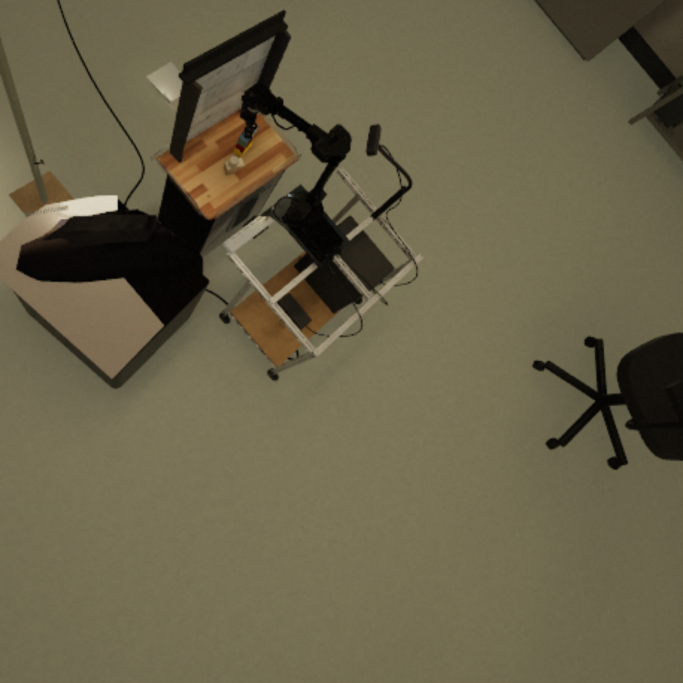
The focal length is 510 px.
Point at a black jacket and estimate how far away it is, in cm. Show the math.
Position in the image: (67, 240)
Edge pixels: (19, 252), (181, 240)
Size in pixels = sqrt((181 - 19)^2 + (252 - 240)^2) = 162 px
True size: about 45.2 cm
Distance from the camera = focal length * true size / size in pixels = 510 * 45.2 / 162 = 142.3 cm
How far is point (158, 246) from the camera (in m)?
1.538
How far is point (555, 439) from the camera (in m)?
2.368
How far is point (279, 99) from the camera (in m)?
1.326
